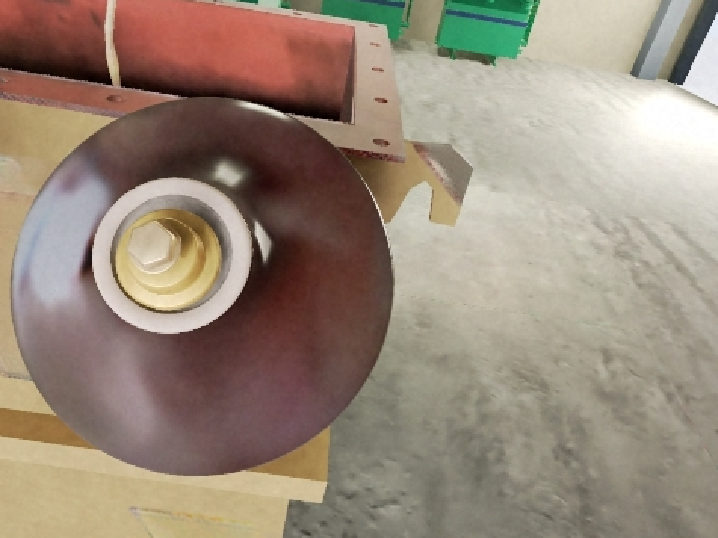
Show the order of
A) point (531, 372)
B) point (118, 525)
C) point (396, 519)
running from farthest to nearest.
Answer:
point (531, 372) → point (396, 519) → point (118, 525)

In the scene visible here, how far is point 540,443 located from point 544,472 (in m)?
0.08

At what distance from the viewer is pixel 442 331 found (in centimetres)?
154.0

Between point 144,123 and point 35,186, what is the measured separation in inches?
11.43

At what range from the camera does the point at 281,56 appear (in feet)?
2.15

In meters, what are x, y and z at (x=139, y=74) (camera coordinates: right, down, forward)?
(-0.280, -0.248, 0.663)

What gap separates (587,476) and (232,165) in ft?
4.13

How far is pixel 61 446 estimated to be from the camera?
54.3 centimetres

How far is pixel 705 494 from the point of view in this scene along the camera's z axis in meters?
1.23

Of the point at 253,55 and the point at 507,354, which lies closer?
the point at 253,55

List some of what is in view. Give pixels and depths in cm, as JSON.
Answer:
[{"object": "brown insulator", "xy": [306, 367], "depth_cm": 17.2}, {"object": "metal screw", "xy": [159, 239], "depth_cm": 11.9}]

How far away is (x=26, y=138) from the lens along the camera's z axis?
0.40m

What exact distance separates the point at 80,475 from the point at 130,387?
56.8 cm

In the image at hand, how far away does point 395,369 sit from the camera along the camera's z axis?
137.5 centimetres

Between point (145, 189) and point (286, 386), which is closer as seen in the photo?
point (145, 189)

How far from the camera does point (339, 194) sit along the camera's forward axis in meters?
0.18

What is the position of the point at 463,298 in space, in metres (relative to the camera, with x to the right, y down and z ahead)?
(0.315, 0.087, 1.700)

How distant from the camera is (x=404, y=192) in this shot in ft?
1.46
